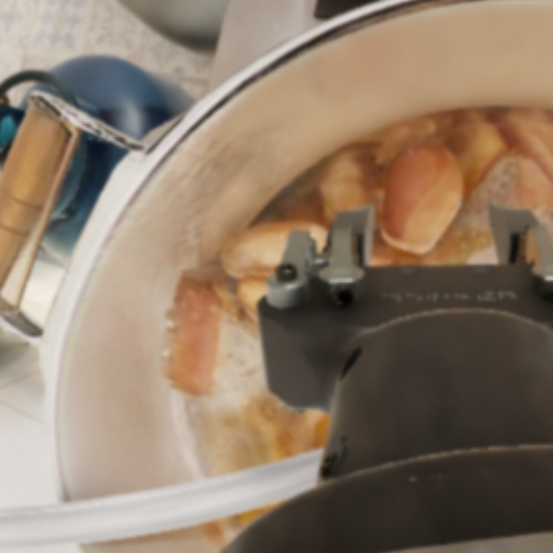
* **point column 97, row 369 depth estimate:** 217 mm
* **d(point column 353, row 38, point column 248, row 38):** 179 mm
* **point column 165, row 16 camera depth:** 865 mm
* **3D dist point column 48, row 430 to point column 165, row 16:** 857 mm
